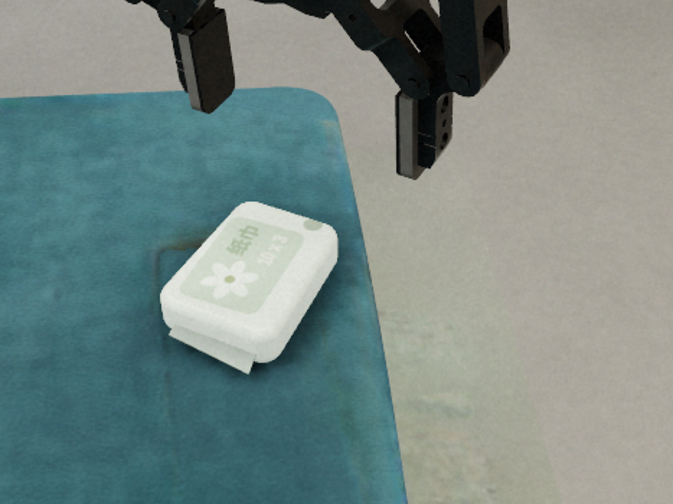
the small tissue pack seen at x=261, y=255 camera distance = 459 millimeters
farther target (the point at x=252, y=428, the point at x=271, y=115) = the point at x=271, y=115
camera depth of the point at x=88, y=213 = 513 millimeters
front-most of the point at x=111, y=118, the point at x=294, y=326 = the point at x=294, y=326
